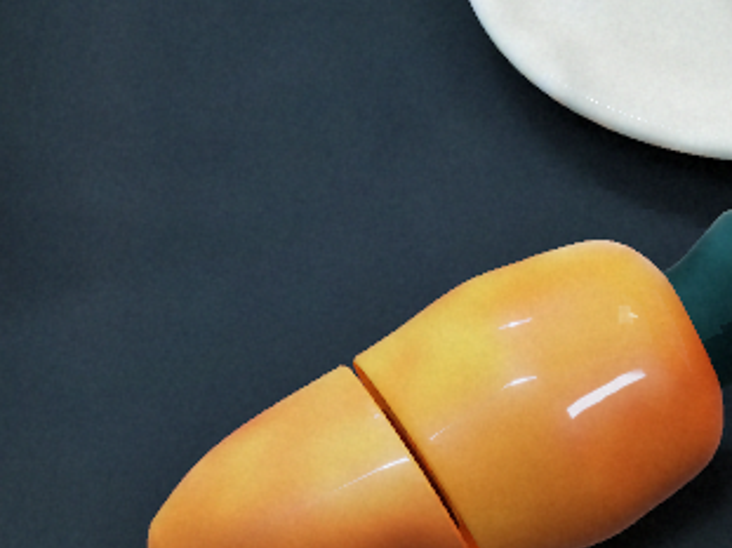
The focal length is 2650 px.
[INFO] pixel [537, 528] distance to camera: 30.4 centimeters.
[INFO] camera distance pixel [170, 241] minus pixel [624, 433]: 6.7 centimeters.
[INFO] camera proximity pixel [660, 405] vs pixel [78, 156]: Pixel [660, 405].
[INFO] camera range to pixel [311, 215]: 36.5 centimeters.
